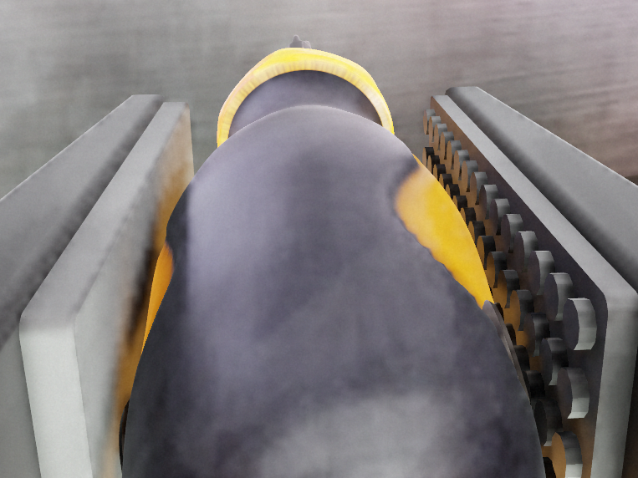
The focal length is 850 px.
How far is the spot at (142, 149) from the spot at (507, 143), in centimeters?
3.5 cm
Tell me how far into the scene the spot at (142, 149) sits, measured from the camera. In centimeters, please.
8.3 cm
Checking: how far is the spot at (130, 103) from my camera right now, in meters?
0.100 m
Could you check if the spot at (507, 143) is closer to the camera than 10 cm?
yes
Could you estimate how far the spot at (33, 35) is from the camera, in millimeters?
262 mm
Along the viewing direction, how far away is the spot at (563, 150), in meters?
0.076 m
